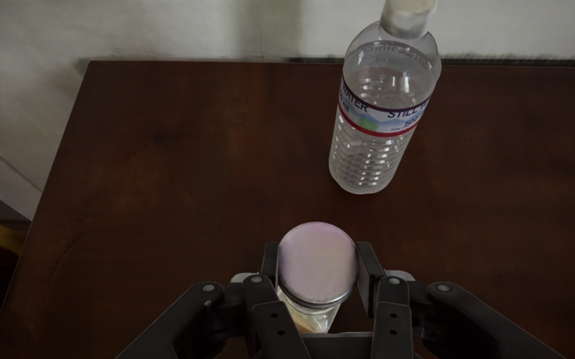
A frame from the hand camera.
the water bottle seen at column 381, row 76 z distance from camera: 9.6 inches
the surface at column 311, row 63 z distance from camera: 18.4 inches
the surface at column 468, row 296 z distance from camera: 5.8 inches
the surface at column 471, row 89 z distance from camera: 17.6 inches
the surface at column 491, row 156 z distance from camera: 15.8 inches
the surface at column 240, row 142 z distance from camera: 16.2 inches
